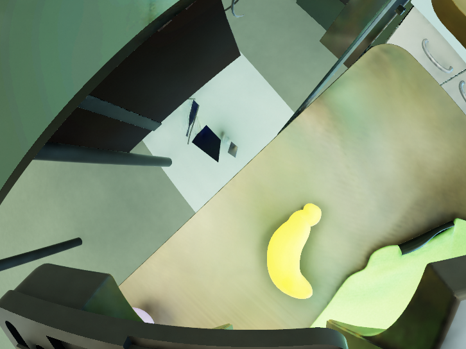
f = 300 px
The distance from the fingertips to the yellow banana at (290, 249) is 5.7 cm.
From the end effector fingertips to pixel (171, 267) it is 10.8 cm.
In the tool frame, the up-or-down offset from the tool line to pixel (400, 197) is 3.8 cm up.
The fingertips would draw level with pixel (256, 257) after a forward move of 7.1 cm.
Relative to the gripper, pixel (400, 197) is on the right.
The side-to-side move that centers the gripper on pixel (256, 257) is 1.6 cm left.
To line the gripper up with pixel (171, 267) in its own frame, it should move 8.2 cm left and 1.6 cm down.
